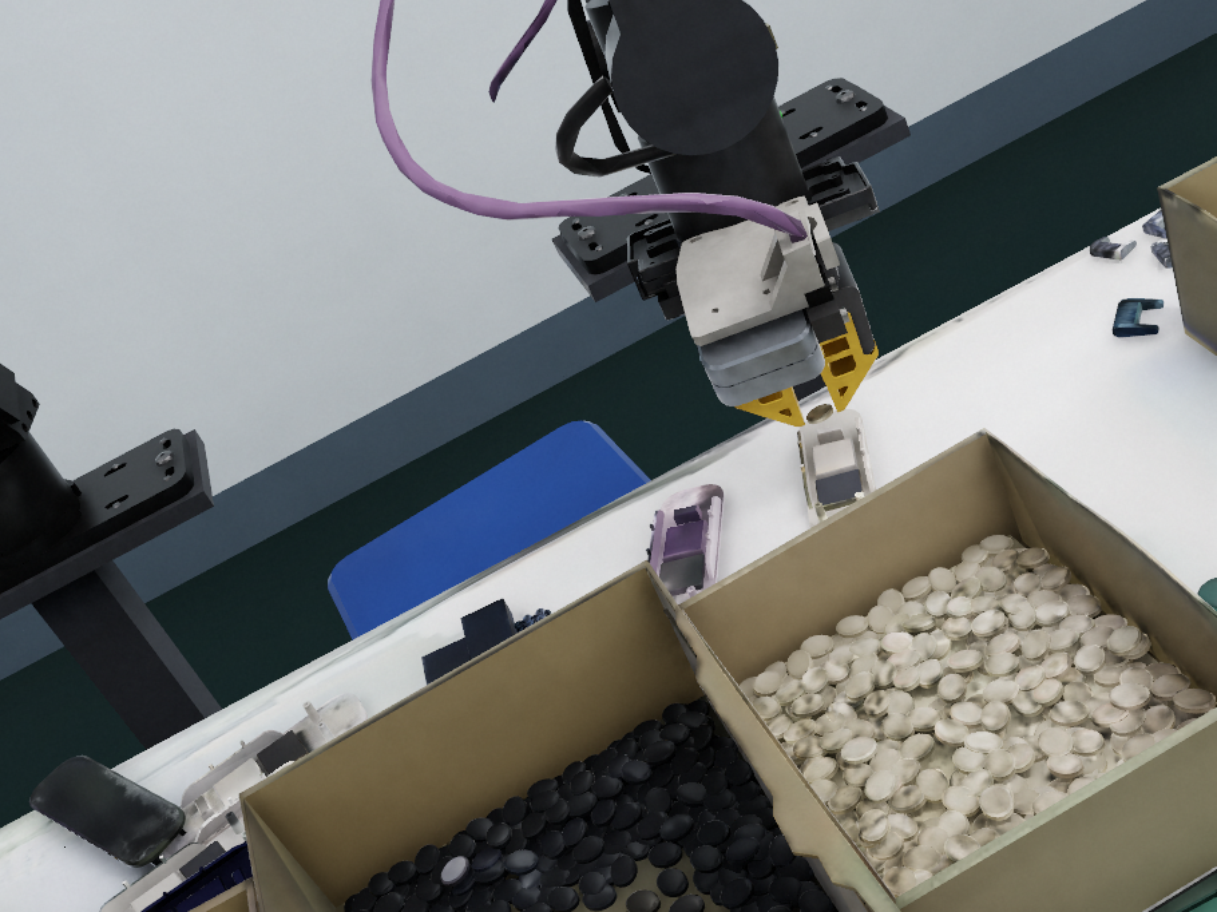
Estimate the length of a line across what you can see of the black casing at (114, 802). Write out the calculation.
True size ≈ 3.2 cm
Endpoints: (90, 843), (129, 779)
Size in the image = √((129 − 90)² + (843 − 779)²) = 75 px
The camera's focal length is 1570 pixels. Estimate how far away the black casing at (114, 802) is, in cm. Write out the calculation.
Depth = focal length × true size / size in the image = 1570 × 3.2 / 75 = 67.0 cm
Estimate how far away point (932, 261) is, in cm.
229.5
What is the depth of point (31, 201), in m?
2.142
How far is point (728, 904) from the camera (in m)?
0.527
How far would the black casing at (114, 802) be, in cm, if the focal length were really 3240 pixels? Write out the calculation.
Depth = focal length × true size / size in the image = 3240 × 3.2 / 75 = 138.2 cm
